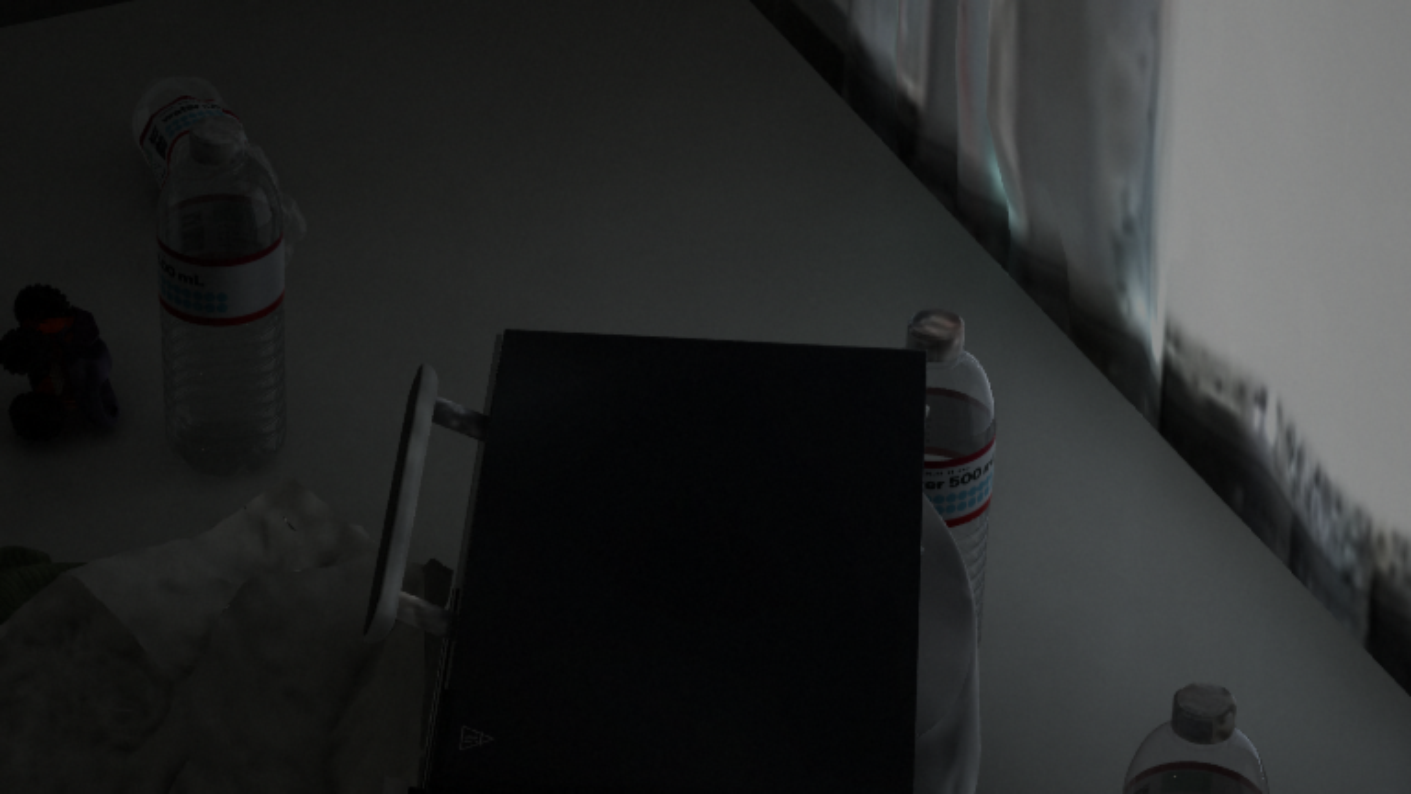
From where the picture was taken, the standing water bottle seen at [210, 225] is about 9 feet away.
